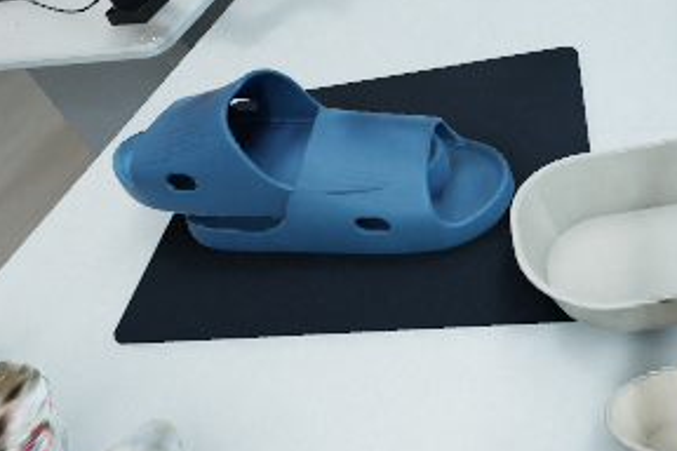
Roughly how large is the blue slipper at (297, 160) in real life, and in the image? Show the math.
True span: about 32.6 cm
Endpoints: (113, 155), (509, 167)
Span in pixels = sqrt((509 - 113)^2 + (167 - 155)^2) = 396 px
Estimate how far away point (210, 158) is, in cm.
45.1
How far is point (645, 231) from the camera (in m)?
0.41
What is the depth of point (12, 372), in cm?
36.6
